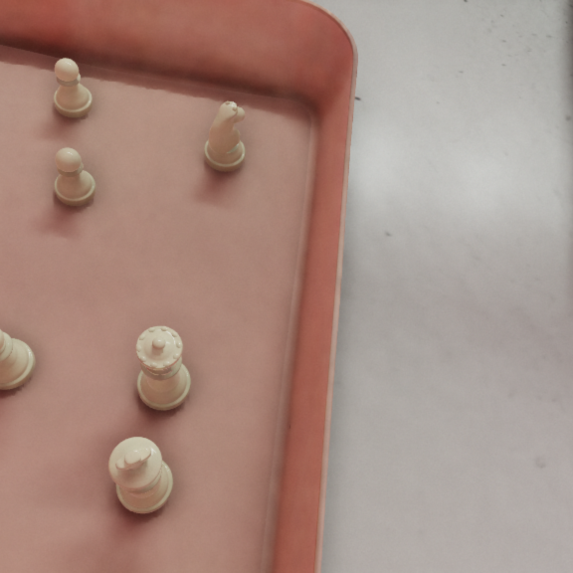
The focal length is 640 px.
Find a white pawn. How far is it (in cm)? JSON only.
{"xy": [70, 168], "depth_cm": 23.1}
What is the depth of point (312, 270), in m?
0.244
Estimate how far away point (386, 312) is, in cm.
25.3
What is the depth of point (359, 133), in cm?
28.9
